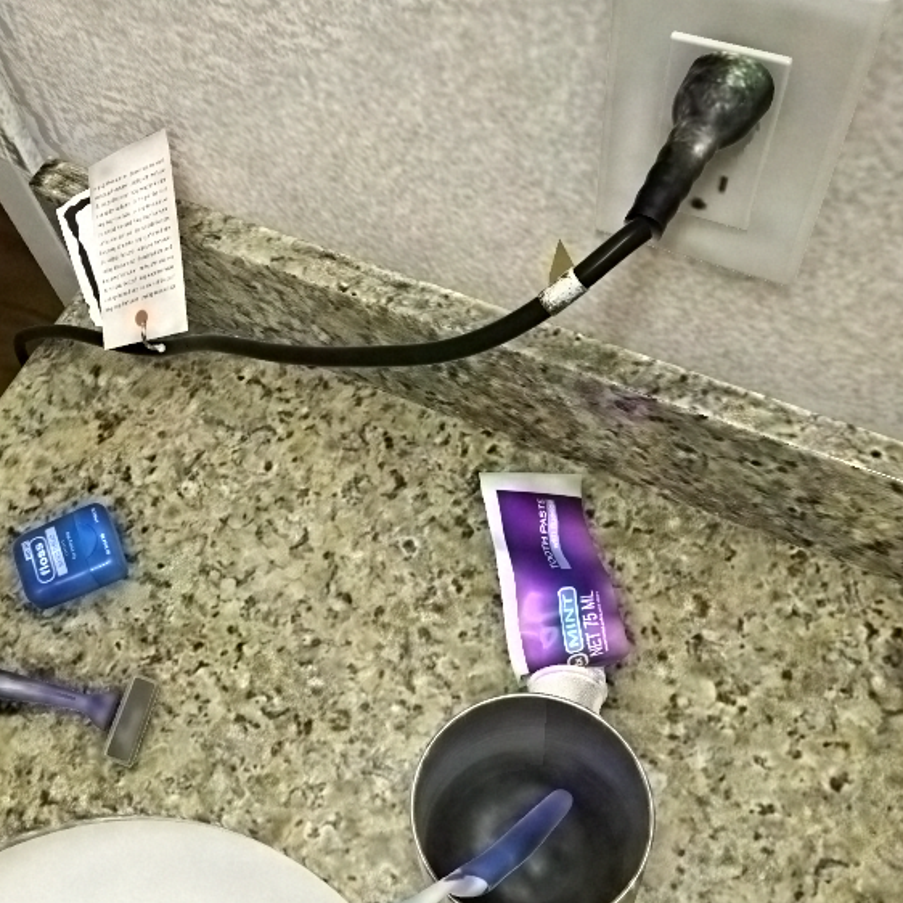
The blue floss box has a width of 2.1 in.
